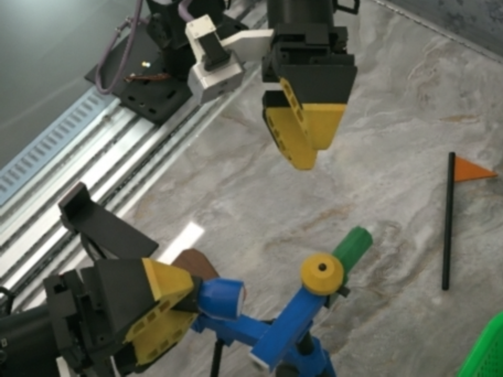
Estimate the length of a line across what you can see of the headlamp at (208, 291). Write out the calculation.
True size ≈ 2.5 cm
Edges: (205, 314), (211, 280)
Size in the image = sqrt((211 - 205)^2 + (314 - 280)^2) = 35 px
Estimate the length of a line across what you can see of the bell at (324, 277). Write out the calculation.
True size ≈ 4.5 cm
Edges: (306, 259), (345, 297)
Size in the image = sqrt((345 - 306)^2 + (297 - 259)^2) = 54 px
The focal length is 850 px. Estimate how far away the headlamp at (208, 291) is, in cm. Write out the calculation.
Depth = focal length * true size / size in the image = 850 * 2.5 / 35 = 60.7 cm
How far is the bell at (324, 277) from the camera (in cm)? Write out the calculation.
Depth = focal length * true size / size in the image = 850 * 4.5 / 54 = 70.8 cm
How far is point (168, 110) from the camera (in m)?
1.094
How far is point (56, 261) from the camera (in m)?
1.009
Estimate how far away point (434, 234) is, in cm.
100.5
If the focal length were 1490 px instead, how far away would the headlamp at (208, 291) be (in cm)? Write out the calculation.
Depth = focal length * true size / size in the image = 1490 * 2.5 / 35 = 106.4 cm
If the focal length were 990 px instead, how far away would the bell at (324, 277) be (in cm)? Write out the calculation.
Depth = focal length * true size / size in the image = 990 * 4.5 / 54 = 82.5 cm
